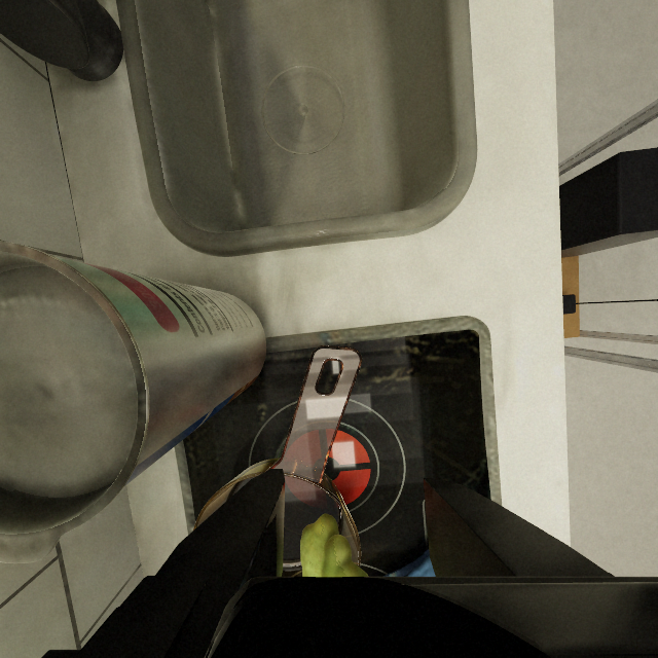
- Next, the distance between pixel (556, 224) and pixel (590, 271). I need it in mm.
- About 1067 millimetres apart.
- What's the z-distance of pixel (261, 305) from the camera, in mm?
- Roughly 125 millimetres from the viewpoint.
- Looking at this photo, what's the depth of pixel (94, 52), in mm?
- I'd estimate 108 millimetres.
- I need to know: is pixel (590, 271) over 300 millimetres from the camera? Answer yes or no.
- yes
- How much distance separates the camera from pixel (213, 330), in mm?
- It's 73 millimetres away.
